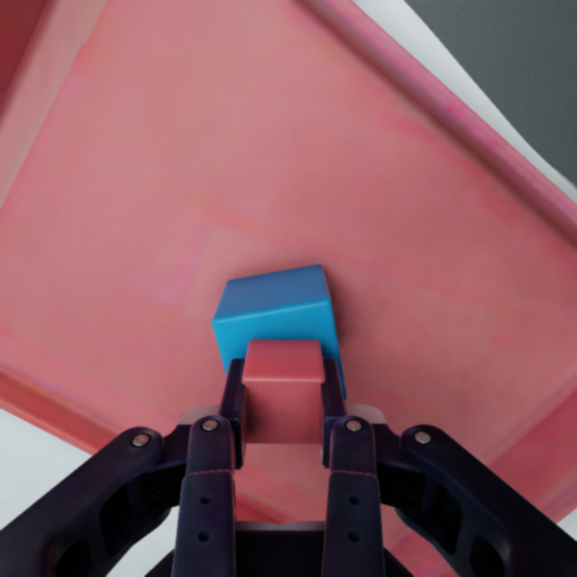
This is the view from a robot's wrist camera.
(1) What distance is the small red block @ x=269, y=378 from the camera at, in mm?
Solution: 146 mm
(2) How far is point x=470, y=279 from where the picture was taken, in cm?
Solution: 21.8 cm
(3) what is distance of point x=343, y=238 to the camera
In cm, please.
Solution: 21.0 cm
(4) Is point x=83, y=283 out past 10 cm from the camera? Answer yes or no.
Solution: Yes
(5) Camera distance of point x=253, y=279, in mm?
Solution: 208 mm
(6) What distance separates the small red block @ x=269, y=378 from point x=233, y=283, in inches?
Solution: 2.9 in
